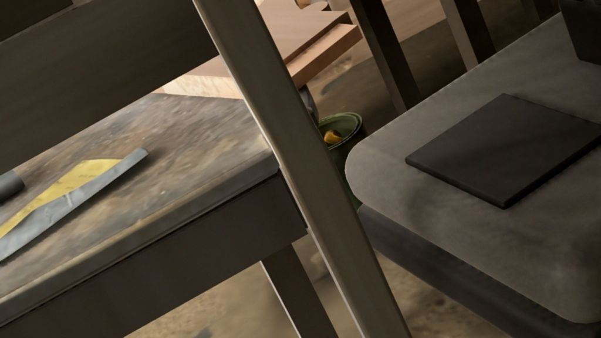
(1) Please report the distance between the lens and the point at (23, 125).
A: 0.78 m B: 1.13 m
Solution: A
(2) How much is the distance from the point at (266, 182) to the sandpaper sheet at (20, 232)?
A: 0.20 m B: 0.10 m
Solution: A
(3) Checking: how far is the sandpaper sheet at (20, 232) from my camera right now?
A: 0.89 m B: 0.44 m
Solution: A
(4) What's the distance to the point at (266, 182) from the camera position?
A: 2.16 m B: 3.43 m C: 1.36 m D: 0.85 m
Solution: D
